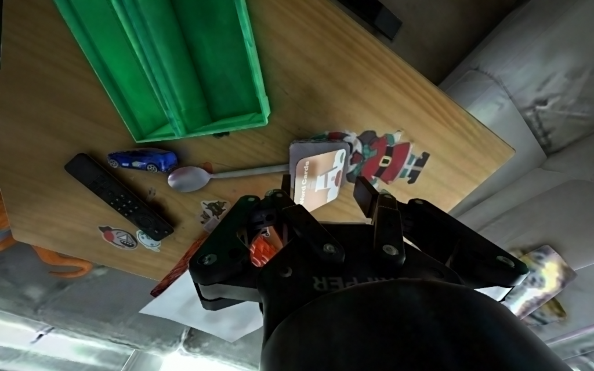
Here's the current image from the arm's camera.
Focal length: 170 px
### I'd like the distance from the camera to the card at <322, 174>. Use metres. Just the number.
0.166

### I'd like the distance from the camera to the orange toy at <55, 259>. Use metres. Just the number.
0.679

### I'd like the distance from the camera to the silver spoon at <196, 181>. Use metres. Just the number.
0.241

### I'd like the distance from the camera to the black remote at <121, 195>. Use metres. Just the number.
0.242

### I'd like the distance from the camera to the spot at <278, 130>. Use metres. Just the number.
0.215

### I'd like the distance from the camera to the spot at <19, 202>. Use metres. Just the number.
0.260

